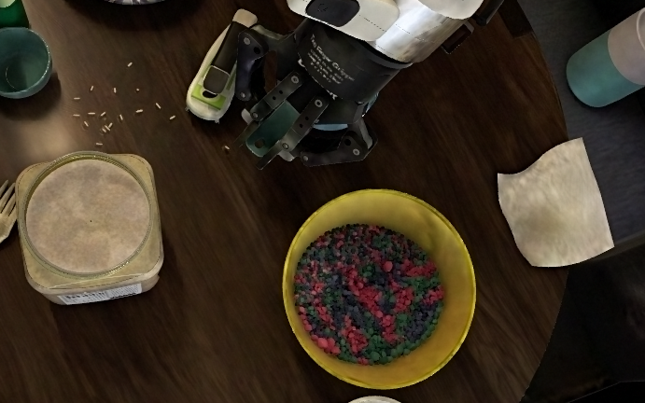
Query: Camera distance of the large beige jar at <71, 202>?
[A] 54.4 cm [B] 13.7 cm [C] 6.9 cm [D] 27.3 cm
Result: A
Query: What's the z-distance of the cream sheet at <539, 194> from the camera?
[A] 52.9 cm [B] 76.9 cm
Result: B
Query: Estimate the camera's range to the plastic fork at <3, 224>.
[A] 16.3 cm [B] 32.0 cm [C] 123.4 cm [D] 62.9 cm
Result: D
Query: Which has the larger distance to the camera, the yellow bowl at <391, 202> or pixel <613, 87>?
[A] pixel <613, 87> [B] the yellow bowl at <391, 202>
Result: A
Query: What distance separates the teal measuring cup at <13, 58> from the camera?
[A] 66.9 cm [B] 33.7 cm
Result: A
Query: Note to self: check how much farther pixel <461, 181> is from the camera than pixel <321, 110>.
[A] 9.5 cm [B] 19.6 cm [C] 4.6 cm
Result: B
